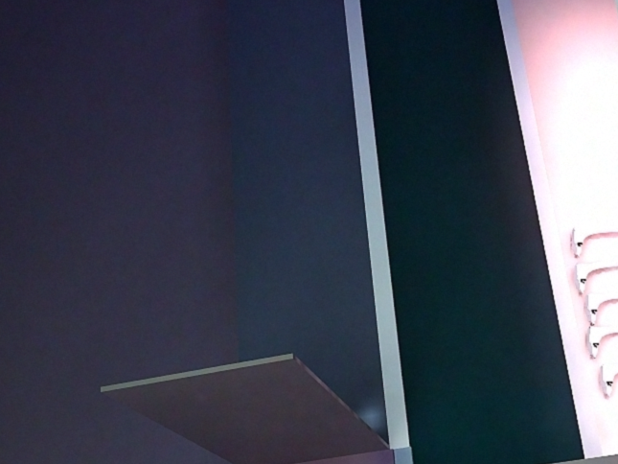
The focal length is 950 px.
The surface at (341,47) nearer to the lens than the surface at (414,460)? Return a boolean.

false

How far back from the lens is the surface at (452,234)?

2.57 m

Guess how far the surface at (529,332) is from the lens.

2.39 m

From this vantage point, how far off is the surface at (539,92)?

2.66 m

Please determine how far apart the surface at (382,121) and the surface at (452,234) are.

0.43 m

distance camera the surface at (382,121)

2.79 m

What depth does the camera see the surface at (356,181) at?

2.71 m

